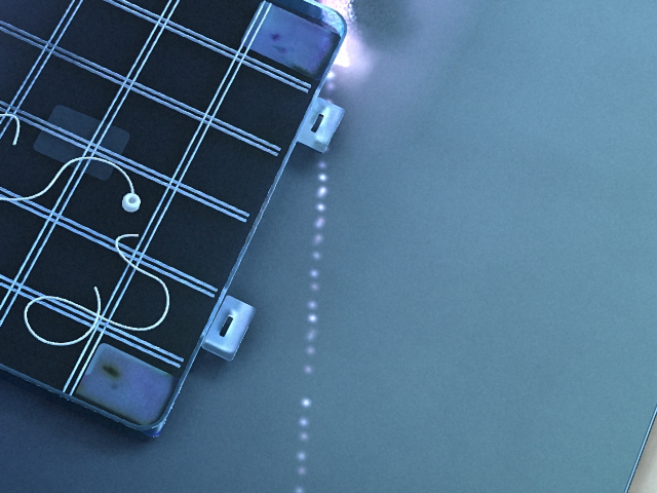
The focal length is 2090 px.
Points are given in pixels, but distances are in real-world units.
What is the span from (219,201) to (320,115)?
0.049 metres

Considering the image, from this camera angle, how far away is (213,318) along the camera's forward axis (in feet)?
2.179

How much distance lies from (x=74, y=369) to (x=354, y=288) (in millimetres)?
99

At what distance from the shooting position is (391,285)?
27.36 inches

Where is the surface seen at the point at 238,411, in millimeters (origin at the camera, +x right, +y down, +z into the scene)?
(-28, 52, 661)

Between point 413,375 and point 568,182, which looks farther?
point 568,182

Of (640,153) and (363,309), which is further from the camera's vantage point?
(640,153)

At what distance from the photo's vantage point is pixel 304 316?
0.683 m

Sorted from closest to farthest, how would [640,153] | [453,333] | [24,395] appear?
[24,395] → [453,333] → [640,153]

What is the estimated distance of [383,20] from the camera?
74.7 centimetres

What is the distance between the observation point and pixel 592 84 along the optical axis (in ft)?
2.468

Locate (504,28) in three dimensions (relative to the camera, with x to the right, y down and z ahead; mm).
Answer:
(64, -79, 757)

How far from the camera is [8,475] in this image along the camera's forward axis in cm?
63.5

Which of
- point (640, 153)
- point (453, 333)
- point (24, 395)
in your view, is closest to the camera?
point (24, 395)

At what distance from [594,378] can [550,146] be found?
0.090m

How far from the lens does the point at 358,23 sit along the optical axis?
744 millimetres

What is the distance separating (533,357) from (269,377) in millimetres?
90

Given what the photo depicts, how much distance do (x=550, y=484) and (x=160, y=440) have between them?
126 mm

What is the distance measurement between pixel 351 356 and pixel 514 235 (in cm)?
7.7

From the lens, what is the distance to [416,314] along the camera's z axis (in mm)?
691

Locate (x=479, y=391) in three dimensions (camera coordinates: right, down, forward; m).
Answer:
(0.049, 0.047, 0.682)

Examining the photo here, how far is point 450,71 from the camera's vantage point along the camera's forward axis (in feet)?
2.436

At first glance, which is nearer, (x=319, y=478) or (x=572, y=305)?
(x=319, y=478)
